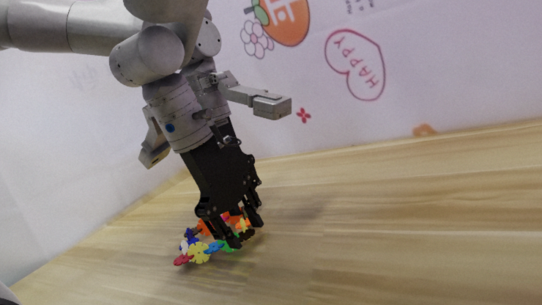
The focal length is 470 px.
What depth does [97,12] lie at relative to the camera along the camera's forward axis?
2.220ft

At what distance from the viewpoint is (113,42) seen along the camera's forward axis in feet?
2.229

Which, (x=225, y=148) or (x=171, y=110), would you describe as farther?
(x=225, y=148)

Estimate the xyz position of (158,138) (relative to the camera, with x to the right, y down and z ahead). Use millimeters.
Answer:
(-154, -19, 641)

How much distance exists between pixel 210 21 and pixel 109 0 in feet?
0.489

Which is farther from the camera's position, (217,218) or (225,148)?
(225,148)

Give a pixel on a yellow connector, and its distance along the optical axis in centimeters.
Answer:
[198,256], 66.1 centimeters

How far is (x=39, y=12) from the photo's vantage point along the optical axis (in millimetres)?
668

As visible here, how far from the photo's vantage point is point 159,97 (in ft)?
1.824

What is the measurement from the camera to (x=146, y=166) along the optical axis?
0.694 meters

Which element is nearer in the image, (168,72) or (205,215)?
(168,72)

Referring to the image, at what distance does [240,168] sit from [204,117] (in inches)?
8.01

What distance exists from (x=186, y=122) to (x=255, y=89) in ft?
0.465

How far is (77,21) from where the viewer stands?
67.2 cm

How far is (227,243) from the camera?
0.657 meters

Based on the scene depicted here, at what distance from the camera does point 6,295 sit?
1.448ft

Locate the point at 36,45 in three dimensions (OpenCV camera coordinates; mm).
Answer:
(-344, -156, 690)

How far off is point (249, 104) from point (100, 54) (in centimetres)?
24.4
